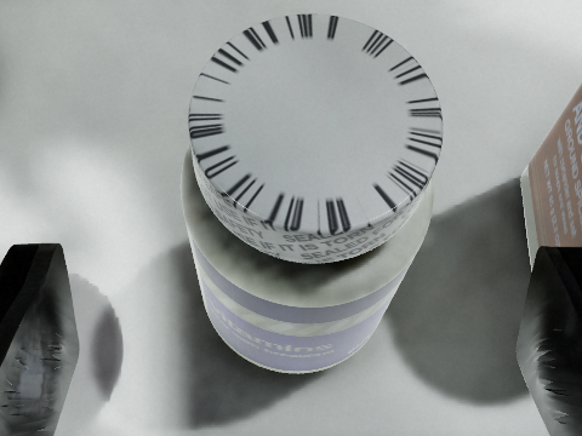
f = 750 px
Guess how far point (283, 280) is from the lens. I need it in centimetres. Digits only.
12.6
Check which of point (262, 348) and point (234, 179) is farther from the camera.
point (262, 348)
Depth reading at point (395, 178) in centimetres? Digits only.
11.3
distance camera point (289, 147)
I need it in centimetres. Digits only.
11.5
